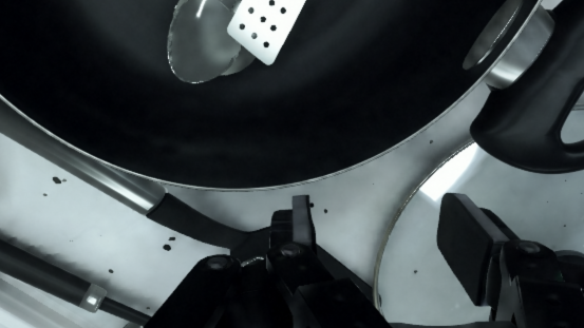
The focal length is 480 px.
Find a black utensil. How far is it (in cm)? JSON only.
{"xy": [26, 269], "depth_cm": 30.8}
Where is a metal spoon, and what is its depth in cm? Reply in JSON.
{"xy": [211, 47], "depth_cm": 26.2}
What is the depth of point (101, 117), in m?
0.225
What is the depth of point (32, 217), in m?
0.318
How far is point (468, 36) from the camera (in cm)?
21.1
